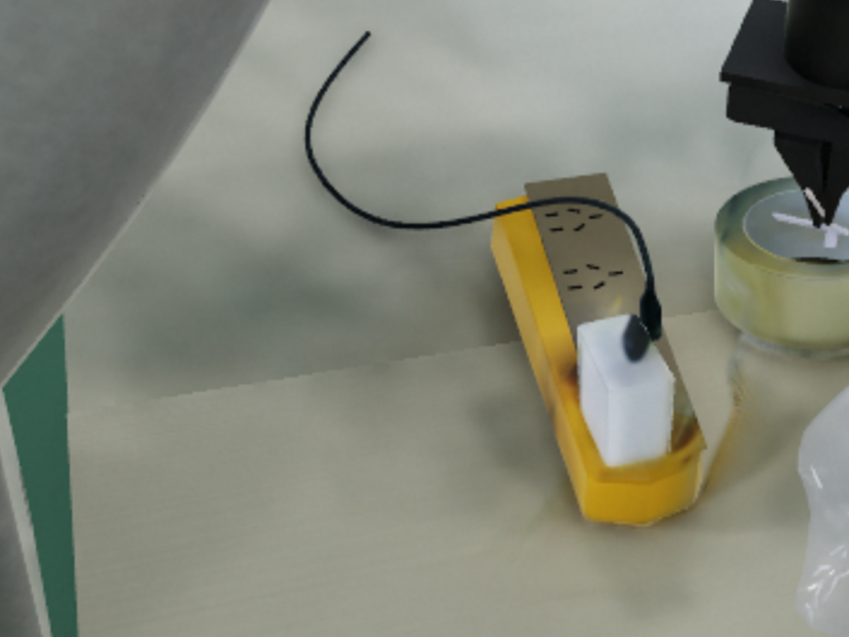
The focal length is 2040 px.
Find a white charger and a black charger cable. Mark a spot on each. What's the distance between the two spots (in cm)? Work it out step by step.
White charger: pixel (628, 414), depth ~ 90.0 cm
Black charger cable: pixel (650, 316), depth ~ 92.1 cm
Gap in the image plane ~ 4.2 cm
Depth gap = 92.1 - 90.0 = 2.1 cm
Distance = sqrt(gap in the image plane**2 + depth gap**2) = sqrt(4.2**2 + 2.1**2) = 4.7 cm
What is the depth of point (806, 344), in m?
1.018
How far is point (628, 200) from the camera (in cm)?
113.6
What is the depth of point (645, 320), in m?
0.923
